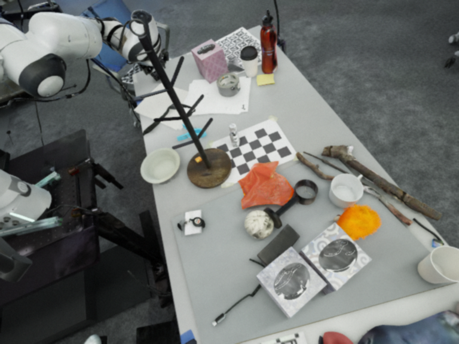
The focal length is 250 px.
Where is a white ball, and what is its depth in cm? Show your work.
Position in the image: (257, 227)
Edge pixels: (244, 224), (273, 224)
Span in pixels = 273 - 244 = 29 px
True span ≈ 8.5 cm
Distance = focal length × true span / span in pixels = 250 × 8.5 / 29 = 73.3 cm
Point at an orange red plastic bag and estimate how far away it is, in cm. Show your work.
Position in the image: (264, 190)
Edge pixels: (241, 186), (288, 182)
Span in pixels = √((288 - 241)² + (186 - 182)²) = 47 px
True span ≈ 16.0 cm
Distance = focal length × true span / span in pixels = 250 × 16.0 / 47 = 85.1 cm
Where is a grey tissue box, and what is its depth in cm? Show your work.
Position in the image: (294, 283)
Edge pixels: (271, 298), (308, 264)
Span in pixels = √((308 - 271)² + (298 - 264)²) = 50 px
True span ≈ 12.1 cm
Distance = focal length × true span / span in pixels = 250 × 12.1 / 50 = 60.5 cm
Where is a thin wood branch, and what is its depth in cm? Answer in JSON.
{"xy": [386, 202], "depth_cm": 73.9}
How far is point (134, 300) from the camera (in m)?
1.385
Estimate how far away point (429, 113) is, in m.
1.745
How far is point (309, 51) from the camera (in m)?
2.332
